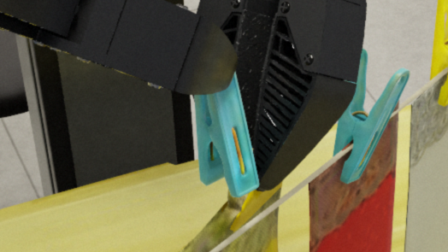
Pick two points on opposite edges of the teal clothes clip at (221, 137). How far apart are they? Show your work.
Physical span: about 2.1 cm
Opposite edges: (197, 142), (248, 132)
Span in the image = sqrt((248 - 197)^2 + (142 - 132)^2) = 52 px
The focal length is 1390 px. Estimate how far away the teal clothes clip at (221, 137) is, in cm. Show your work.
Distance from the camera = focal length * physical span / span in the image = 1390 * 2.1 / 52 = 56.1 cm
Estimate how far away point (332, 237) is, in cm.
62.7
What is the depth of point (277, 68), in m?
0.55
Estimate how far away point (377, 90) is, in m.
2.43
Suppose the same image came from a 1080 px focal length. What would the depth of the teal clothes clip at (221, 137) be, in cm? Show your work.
Distance from the camera = focal length * physical span / span in the image = 1080 * 2.1 / 52 = 43.6 cm
